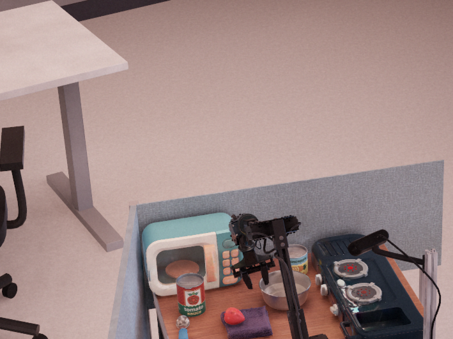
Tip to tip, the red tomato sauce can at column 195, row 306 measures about 0.1 m.
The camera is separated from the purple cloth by 3.0 m.
